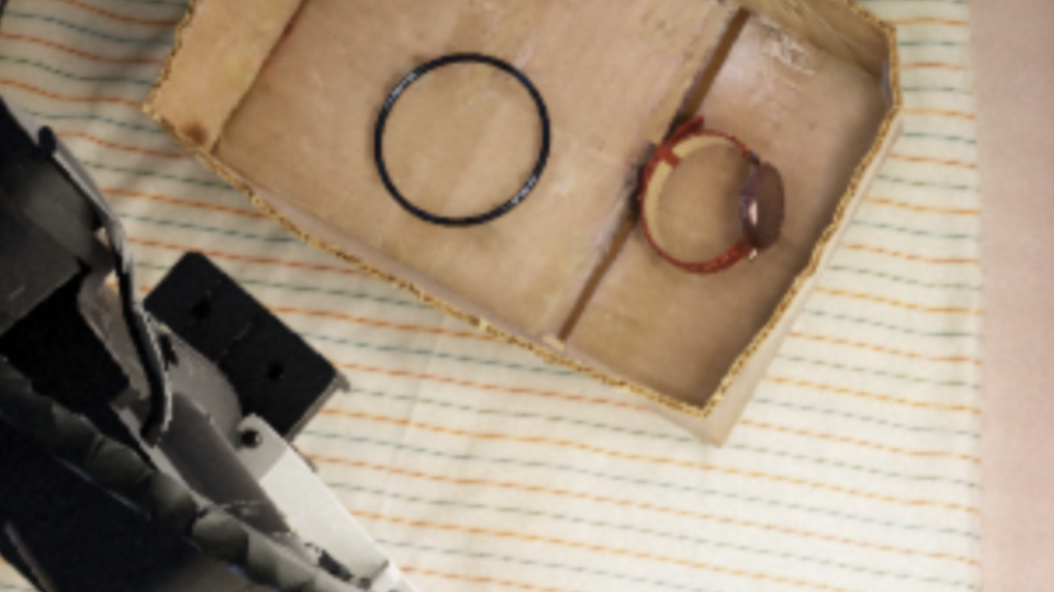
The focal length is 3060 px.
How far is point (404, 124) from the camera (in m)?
1.194
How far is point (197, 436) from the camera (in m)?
0.765
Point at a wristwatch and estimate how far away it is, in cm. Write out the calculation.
Pixel: (754, 232)
Opposite edges: (655, 149), (759, 253)
Apparent span = sqrt((759 - 655)^2 + (253 - 149)^2) = 147 px
Physical span: about 5.7 cm
Depth = focal length * physical span / apparent span = 3060 * 5.7 / 147 = 118.7 cm
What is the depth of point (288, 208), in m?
1.156
